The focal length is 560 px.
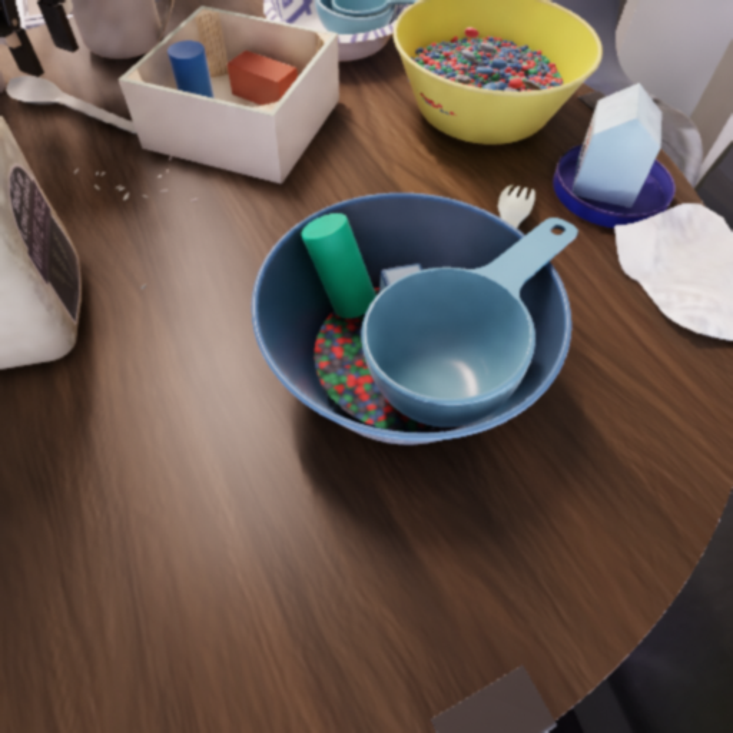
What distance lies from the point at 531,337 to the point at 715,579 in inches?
34.82

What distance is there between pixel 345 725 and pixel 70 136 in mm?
503

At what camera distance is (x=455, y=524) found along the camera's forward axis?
30.8 cm

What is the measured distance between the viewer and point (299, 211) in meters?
0.45

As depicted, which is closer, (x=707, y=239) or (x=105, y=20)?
(x=707, y=239)

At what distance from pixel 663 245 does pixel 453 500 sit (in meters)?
0.26

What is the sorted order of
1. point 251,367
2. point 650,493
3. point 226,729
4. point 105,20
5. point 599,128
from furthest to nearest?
point 105,20, point 599,128, point 251,367, point 650,493, point 226,729

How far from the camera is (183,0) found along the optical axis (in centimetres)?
64.2

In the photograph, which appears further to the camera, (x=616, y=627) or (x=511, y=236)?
(x=511, y=236)

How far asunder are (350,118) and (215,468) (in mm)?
357

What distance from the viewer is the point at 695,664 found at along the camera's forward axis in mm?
856

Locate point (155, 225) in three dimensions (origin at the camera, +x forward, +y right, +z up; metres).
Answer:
(0.434, -0.163, 0.109)

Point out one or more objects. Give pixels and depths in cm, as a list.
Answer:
- yellow bowl [427,16]: 51.9 cm
- white napkin [702,241]: 43.0 cm
- spoon [52,93]: 52.3 cm
- teal cup [430,345]: 34.9 cm

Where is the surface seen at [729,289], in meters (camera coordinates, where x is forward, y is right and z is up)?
(0.399, 0.257, 0.054)

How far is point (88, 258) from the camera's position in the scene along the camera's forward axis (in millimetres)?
413

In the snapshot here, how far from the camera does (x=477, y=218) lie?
14.01 inches

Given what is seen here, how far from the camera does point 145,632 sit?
0.900ft

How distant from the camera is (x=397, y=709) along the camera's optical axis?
0.849 feet
